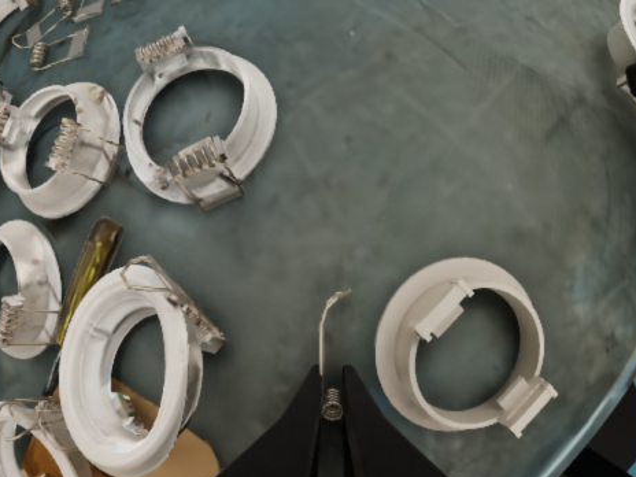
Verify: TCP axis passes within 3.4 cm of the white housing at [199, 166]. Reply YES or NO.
NO.
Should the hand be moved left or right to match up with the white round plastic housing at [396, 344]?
Right.
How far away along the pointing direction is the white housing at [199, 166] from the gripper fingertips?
1.2 cm.
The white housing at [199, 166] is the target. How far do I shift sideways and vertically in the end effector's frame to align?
Left by 3.8 cm; up by 6.4 cm.
